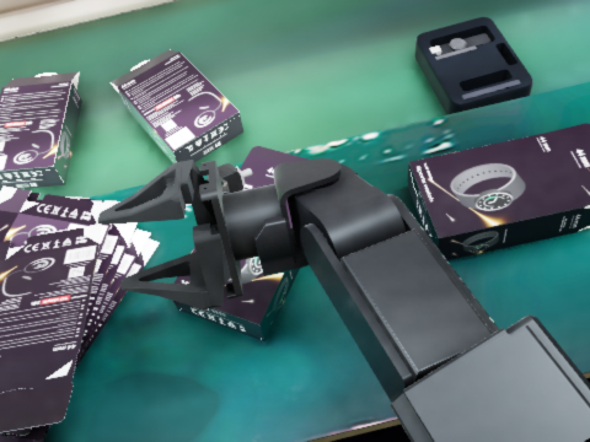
Prompt: Of the dark purple box located at (17, 158) and point (457, 247), which lies nearer to the camera?
Response: point (457, 247)

Prompt: Of point (25, 259) and point (572, 71), which lies nearer to the camera?
Response: point (25, 259)

Prompt: Of point (497, 432) and point (298, 297), which lies nearer to the camera?
Response: point (497, 432)

Prompt: Of point (450, 178) and point (456, 279), which lies nearer to the camera?
Response: point (456, 279)

Prompt: In three-dimensional space, how far apart are point (456, 279) and the dark purple box located at (17, 158) (cm)?
Response: 61.7 centimetres

